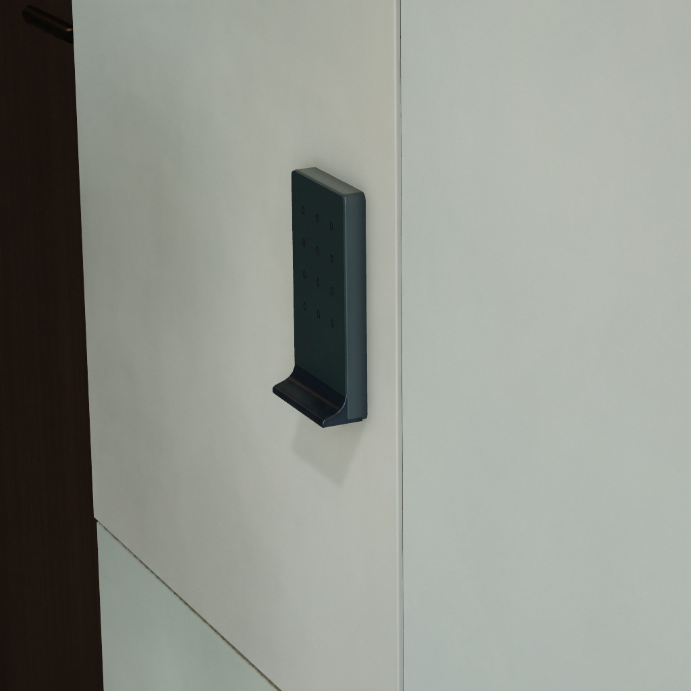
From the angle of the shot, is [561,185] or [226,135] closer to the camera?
[561,185]

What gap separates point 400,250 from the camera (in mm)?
1133

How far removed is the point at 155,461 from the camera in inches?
56.25

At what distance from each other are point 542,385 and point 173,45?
363 mm

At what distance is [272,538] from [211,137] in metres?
0.192

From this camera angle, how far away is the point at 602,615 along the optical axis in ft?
3.341

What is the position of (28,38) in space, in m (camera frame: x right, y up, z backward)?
(-0.341, 0.330, -2.947)

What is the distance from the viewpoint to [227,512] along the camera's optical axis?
1.347m

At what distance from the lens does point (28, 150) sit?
118.29 inches

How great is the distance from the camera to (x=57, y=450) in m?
3.066

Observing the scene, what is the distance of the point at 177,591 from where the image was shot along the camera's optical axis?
1.428 meters

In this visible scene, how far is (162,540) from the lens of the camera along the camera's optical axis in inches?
56.58

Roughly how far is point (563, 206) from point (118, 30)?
1.461 feet

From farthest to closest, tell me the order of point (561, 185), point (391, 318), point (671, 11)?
point (391, 318) → point (561, 185) → point (671, 11)

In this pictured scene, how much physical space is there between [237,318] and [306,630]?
15.1 centimetres

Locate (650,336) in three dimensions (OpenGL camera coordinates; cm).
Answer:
(10.7, 0.3, -95.7)

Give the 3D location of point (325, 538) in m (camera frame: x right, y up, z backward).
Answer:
(-0.009, -0.088, -1.242)

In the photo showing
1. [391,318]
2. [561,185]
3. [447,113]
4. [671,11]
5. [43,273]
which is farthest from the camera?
[43,273]

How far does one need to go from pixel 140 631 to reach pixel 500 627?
436 millimetres

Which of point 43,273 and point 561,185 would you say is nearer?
point 561,185

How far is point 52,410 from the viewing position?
306.3cm

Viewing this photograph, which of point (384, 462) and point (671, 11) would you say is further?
point (384, 462)

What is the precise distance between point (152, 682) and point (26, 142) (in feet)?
5.220
